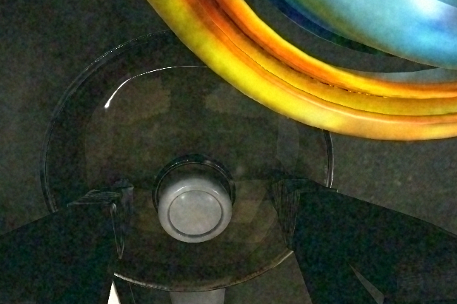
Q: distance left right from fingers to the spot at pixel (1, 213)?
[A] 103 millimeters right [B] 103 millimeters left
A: [B]
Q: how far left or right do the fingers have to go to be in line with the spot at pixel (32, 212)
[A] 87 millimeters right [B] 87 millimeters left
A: [B]
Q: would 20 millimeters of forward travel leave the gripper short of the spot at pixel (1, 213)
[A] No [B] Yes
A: [B]
